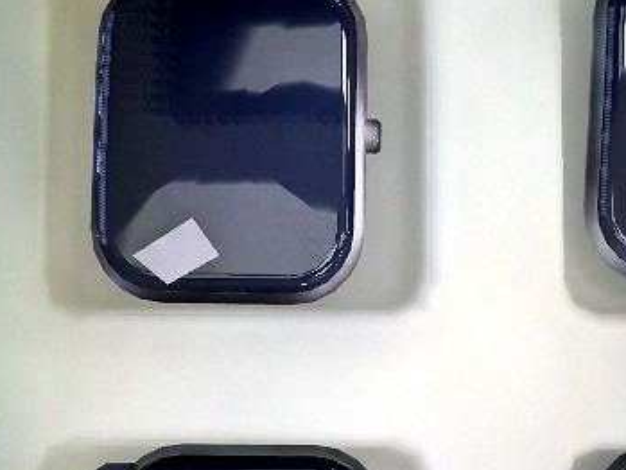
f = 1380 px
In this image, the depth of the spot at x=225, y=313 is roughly 201 mm.
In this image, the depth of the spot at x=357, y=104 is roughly 202 mm.
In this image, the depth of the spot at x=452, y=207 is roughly 197 mm.
